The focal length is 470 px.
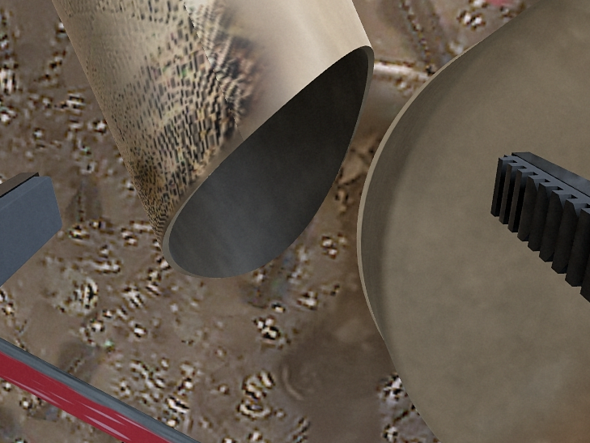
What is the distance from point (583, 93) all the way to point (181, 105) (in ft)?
0.36

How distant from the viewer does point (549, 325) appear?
139 mm

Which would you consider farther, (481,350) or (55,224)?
(481,350)

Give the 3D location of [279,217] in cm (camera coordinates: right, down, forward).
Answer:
(-0.7, -0.2, 20.1)

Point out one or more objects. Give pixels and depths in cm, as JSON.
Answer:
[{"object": "red strip", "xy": [20, 373], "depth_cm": 22.8}]

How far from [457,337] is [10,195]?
0.403 ft

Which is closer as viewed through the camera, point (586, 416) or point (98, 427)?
point (586, 416)

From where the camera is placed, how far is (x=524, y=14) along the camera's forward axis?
0.14m

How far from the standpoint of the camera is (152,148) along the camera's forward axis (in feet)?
0.43

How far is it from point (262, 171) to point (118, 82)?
8.2 cm

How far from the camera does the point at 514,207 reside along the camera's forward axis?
90 mm

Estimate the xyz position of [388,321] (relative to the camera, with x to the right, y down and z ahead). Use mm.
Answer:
(30, 31, 149)

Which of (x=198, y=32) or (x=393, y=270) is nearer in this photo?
(x=198, y=32)

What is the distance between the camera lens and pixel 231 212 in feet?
0.64

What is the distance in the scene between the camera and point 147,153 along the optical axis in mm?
132

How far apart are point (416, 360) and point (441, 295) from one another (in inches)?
0.90

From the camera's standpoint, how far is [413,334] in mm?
146

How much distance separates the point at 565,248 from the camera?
0.244 ft
